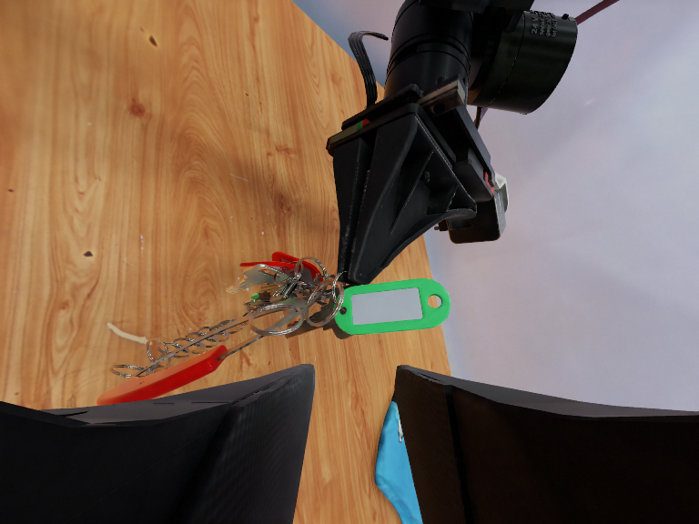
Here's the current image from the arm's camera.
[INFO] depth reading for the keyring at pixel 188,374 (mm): 96
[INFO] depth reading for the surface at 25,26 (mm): 203
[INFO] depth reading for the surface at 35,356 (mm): 172
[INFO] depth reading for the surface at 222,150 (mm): 305
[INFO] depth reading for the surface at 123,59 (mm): 249
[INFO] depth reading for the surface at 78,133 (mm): 213
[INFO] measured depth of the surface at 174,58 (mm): 286
